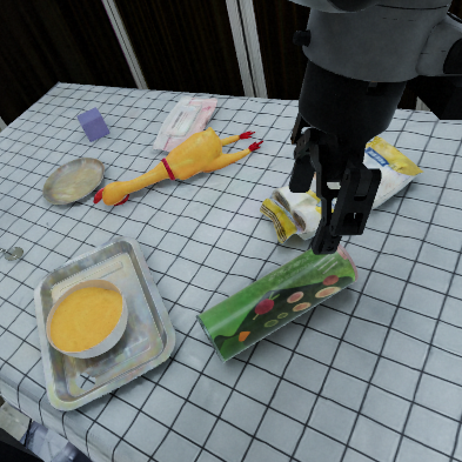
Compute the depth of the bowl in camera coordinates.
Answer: About 56.1 centimetres.
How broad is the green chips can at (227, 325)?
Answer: Approximately 6.3 centimetres.
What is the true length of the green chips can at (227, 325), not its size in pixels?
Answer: It comes to about 19.8 centimetres.
